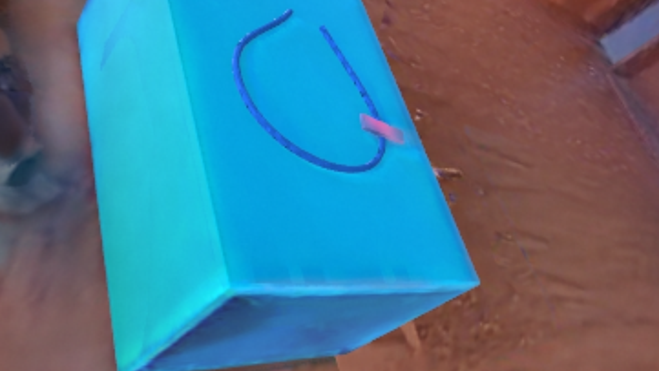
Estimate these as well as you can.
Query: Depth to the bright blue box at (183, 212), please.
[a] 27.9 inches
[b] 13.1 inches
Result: b
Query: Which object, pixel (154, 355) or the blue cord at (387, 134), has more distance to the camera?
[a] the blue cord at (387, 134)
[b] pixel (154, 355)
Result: a
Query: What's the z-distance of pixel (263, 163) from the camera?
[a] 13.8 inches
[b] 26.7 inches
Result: a
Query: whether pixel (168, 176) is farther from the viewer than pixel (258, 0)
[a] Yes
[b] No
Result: b
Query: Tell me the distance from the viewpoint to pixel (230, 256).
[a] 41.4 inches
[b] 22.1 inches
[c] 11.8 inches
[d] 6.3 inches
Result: c
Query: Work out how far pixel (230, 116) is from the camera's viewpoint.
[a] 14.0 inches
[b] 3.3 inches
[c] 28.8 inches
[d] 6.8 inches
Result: a
